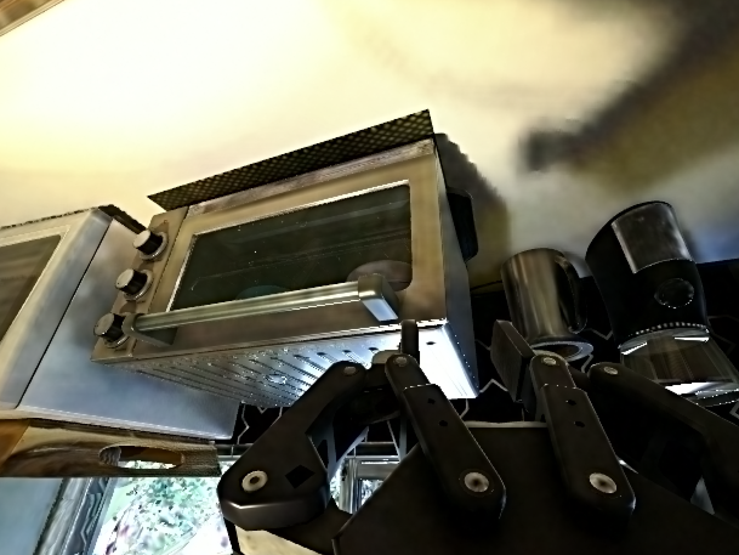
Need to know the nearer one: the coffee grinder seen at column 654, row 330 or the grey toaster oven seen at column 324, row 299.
the grey toaster oven

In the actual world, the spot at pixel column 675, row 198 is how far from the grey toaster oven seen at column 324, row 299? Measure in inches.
21.3 inches

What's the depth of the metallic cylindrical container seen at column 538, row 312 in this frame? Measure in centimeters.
53.3 centimeters

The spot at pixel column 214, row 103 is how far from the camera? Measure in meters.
0.403 meters

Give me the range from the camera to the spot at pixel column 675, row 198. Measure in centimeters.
47.1 centimeters

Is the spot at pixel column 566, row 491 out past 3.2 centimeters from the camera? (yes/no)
yes

